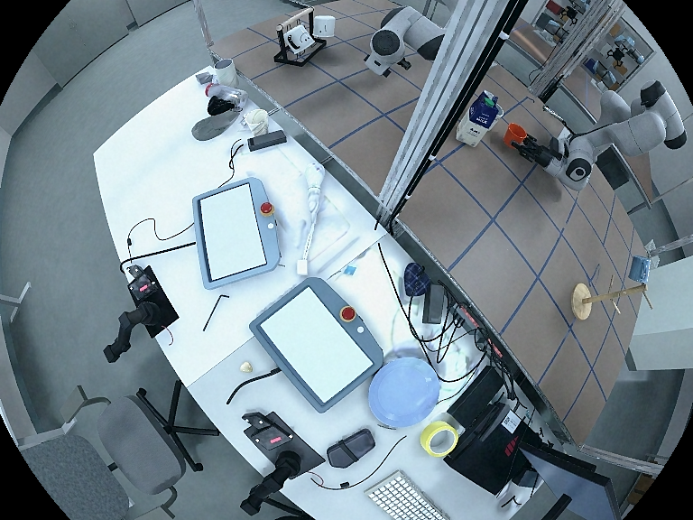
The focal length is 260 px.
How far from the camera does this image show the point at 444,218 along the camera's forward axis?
69.1cm

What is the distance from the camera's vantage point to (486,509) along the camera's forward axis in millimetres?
534

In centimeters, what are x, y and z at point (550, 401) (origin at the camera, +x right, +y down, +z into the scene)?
(66.4, 45.9, 57.6)

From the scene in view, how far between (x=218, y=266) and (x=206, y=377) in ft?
1.04

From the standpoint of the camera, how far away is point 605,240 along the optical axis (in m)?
0.76

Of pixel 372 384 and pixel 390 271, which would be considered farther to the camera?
pixel 390 271

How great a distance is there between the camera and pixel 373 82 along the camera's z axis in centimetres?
81.6

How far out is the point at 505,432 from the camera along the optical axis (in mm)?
572

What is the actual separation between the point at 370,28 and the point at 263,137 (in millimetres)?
872

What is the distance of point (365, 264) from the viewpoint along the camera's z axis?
2.378ft

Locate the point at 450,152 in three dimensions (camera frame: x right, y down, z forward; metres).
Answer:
(0.340, -0.352, 0.757)

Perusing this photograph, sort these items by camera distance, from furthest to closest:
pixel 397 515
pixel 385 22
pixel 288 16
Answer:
pixel 288 16
pixel 397 515
pixel 385 22

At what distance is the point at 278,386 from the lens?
24.48 inches

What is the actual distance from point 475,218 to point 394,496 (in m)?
0.87

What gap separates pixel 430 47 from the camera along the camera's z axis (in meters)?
0.47

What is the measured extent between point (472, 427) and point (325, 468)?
1.456 feet

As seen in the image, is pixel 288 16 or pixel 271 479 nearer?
pixel 271 479
